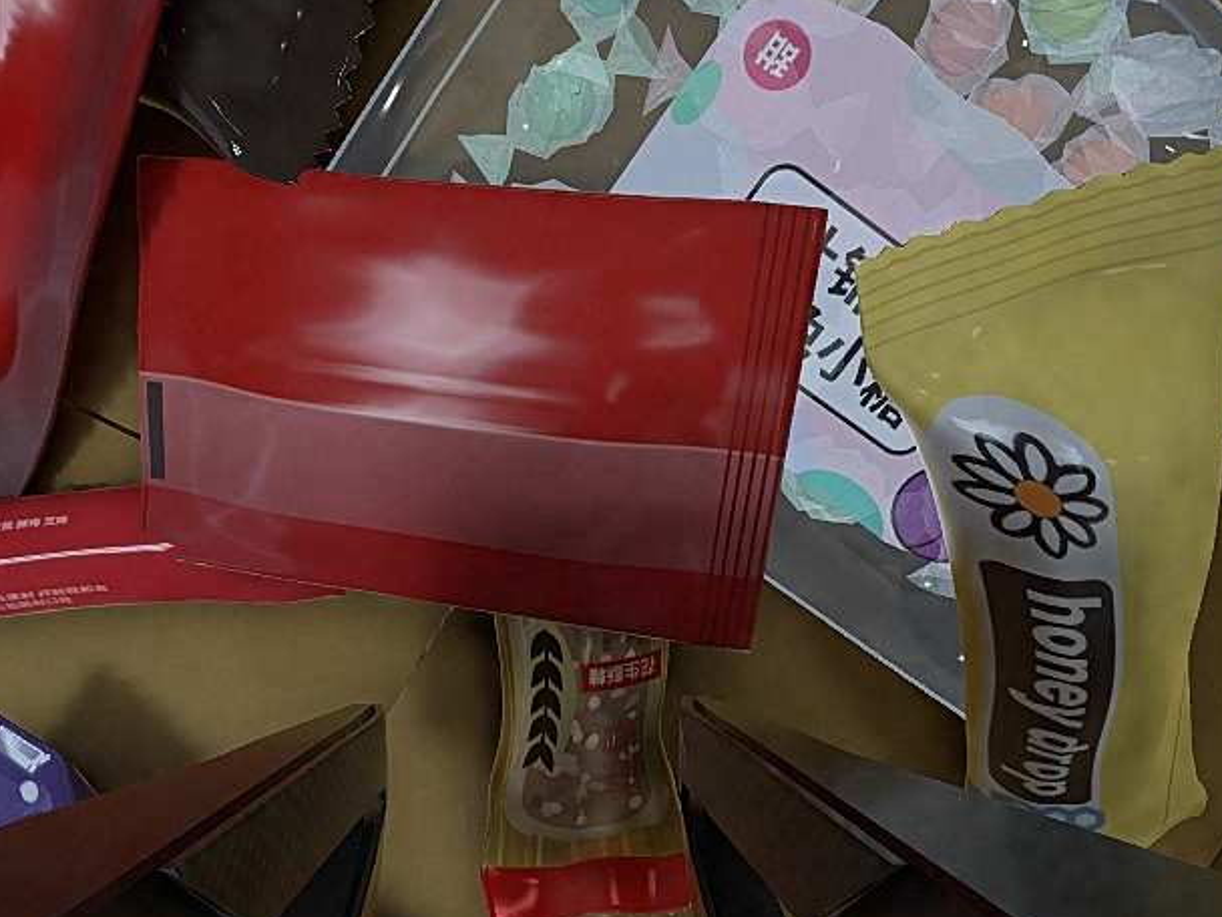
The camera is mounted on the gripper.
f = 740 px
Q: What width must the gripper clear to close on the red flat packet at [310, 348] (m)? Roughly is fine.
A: 0.05 metres
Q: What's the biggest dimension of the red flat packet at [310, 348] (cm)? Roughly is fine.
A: 8 centimetres
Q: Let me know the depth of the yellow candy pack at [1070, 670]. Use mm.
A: 81 millimetres
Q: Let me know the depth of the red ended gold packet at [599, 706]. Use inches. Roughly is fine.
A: 4 inches
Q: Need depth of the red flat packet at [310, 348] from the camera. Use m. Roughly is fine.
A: 0.09 metres
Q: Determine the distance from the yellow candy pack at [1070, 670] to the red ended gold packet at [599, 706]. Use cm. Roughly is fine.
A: 5 centimetres
